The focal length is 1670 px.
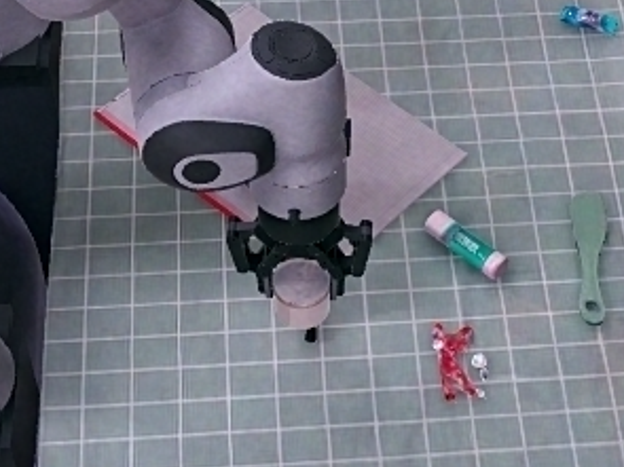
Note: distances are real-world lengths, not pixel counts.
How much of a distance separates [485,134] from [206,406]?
0.455 meters

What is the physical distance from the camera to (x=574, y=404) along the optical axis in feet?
5.351

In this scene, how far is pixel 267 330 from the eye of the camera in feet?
5.540

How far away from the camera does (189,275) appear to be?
5.681 feet

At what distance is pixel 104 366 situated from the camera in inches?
65.55

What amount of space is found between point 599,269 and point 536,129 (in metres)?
0.197

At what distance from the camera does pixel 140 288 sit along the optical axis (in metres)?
1.723

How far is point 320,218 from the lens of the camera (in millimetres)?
1494

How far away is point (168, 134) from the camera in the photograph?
53.72 inches

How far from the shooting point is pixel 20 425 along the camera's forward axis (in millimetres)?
1672

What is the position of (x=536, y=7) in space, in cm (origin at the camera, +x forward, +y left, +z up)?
(196.1, -26.4, 26.6)

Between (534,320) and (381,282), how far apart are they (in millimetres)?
160

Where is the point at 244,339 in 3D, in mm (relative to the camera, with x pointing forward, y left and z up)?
(1683, 68, -106)

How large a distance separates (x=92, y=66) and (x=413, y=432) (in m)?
0.598

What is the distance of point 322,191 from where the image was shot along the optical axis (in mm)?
1453

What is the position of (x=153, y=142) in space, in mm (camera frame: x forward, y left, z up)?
(1373, 130, 75)

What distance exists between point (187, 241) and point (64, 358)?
18.5 centimetres
